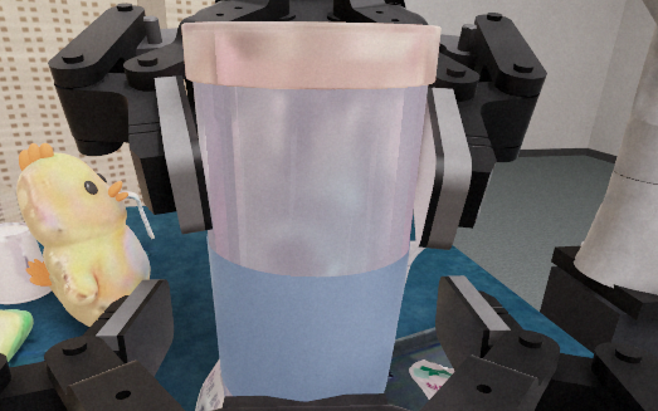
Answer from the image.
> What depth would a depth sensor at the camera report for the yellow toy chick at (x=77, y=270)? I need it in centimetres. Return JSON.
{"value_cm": 44.6}
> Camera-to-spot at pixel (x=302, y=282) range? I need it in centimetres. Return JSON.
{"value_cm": 9.9}
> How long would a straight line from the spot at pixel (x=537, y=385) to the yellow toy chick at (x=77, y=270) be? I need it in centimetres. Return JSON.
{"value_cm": 46.5}
